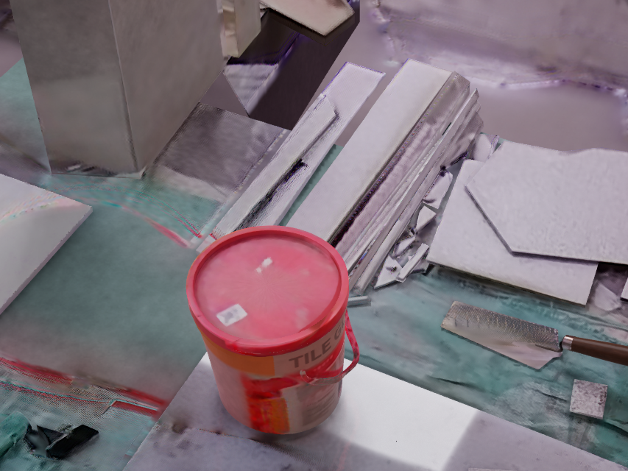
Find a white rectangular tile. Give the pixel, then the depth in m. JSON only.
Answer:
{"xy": [553, 277], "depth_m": 2.324}

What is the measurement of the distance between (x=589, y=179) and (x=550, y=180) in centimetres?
7.2

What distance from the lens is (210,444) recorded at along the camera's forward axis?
2128 mm

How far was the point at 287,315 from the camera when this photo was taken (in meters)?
1.989

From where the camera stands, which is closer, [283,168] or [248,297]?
[248,297]

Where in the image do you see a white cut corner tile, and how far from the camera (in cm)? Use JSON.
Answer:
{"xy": [590, 220], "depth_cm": 240.6}

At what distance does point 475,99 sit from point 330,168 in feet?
1.134

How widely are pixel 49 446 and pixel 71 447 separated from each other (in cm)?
3.4

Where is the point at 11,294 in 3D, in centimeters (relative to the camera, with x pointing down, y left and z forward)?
(10.0, 51.6, 234.7)

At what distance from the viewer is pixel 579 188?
2.459 metres

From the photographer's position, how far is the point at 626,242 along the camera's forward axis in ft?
7.790

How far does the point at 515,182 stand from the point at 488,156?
0.334 ft

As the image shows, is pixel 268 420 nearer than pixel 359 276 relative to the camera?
Yes

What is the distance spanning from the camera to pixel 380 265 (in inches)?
93.26

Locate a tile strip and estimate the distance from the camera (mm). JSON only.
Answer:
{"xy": [347, 241], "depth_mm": 2388}

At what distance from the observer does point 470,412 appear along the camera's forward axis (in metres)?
2.151

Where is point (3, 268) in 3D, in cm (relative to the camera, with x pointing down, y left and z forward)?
(5.7, 53.9, 238.9)

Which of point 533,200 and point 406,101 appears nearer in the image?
point 533,200

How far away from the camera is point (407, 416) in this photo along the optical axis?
2.151 m

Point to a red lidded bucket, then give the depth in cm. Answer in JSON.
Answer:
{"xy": [272, 394], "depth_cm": 203.6}

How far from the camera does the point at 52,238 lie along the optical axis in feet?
7.992
